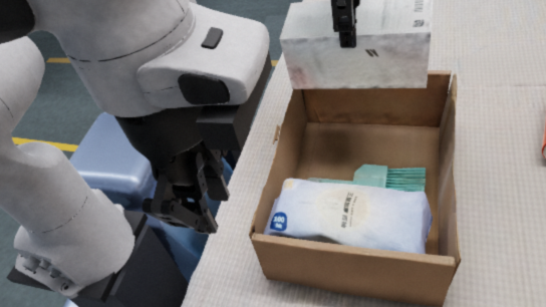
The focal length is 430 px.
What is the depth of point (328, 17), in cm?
61.6
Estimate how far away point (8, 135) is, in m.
0.510
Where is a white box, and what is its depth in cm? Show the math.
Pixel: (396, 37)
Edge pixels: (280, 41), (430, 40)
Size in the image = sqrt((430 - 280)^2 + (41 - 40)^2) = 150 px
Physical size ≈ 20.1 cm
Distance = focal length * physical size / size in the image = 430 * 20.1 / 150 = 57.6 cm
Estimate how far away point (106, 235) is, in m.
0.690
